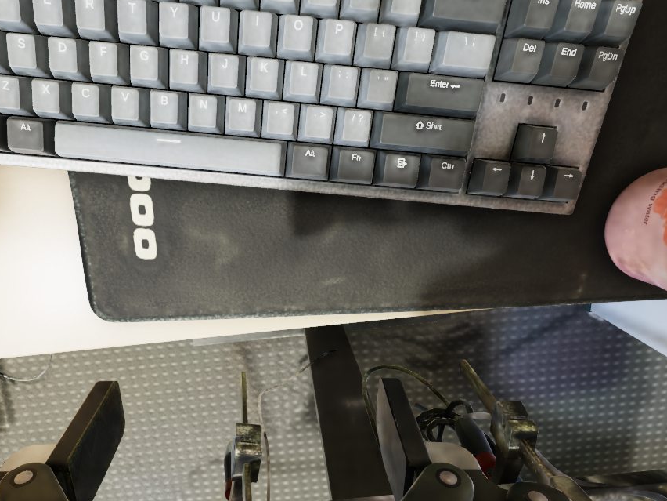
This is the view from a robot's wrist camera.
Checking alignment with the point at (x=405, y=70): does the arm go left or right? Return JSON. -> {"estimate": "right"}
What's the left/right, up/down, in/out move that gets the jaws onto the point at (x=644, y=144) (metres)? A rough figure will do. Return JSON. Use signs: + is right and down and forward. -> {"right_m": 0.22, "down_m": -0.07, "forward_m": 0.13}
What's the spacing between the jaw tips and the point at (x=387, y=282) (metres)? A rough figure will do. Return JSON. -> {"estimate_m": 0.14}
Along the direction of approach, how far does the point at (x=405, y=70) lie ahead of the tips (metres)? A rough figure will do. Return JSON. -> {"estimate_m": 0.11}
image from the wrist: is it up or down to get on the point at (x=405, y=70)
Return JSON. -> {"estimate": "up"}
